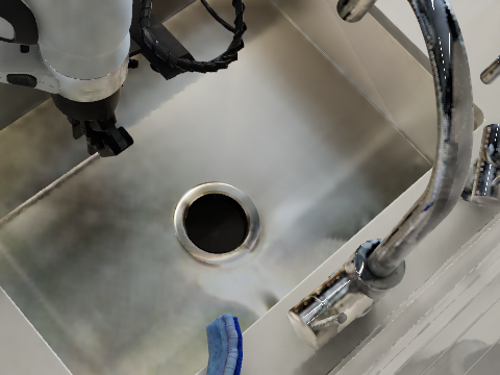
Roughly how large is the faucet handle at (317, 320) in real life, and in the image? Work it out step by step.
Actual size ~ 4.7 cm
Endpoints: (298, 302), (333, 336)
Apparent size = sqrt((333 - 298)**2 + (336 - 302)**2) = 49 px
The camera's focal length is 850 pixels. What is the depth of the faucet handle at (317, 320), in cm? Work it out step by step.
Depth = focal length * actual size / apparent size = 850 * 4.7 / 49 = 81.5 cm
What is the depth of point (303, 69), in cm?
121.3
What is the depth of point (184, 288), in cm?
106.8
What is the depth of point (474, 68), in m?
1.054
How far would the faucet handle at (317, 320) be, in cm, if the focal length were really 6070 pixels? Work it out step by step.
Depth = focal length * actual size / apparent size = 6070 * 4.7 / 49 = 582.2 cm
